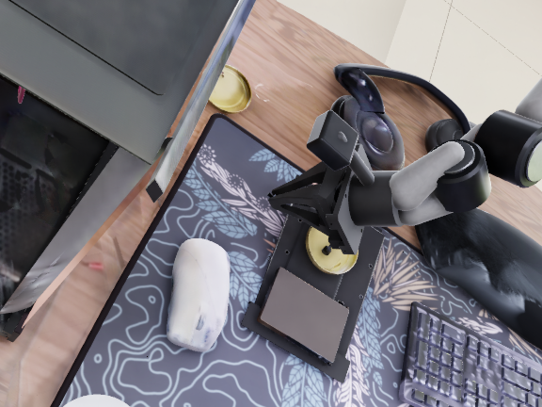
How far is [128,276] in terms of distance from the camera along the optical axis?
2.338 feet

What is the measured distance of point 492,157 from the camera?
0.679m

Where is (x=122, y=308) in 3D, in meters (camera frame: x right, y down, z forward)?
(-0.149, 0.105, 0.697)

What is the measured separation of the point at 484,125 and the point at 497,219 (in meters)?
0.296

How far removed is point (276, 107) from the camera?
90.6 centimetres

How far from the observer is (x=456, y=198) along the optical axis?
682 mm

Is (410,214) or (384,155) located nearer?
(410,214)

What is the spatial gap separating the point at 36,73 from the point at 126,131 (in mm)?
49

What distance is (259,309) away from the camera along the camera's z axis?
2.511ft

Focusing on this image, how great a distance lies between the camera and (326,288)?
819 mm

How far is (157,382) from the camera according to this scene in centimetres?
68.6

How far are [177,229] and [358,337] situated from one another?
251mm

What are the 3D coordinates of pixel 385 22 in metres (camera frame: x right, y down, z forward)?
(0.394, -0.624, 2.419)

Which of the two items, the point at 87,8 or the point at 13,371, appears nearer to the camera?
the point at 87,8

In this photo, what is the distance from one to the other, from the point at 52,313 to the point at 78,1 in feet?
1.286

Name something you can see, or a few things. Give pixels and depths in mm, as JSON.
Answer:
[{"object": "white mouse", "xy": [186, 314], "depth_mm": 697}, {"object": "hard drive", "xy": [287, 305], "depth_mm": 773}]

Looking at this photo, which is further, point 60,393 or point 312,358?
point 312,358

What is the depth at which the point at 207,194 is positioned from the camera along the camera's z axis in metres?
0.799
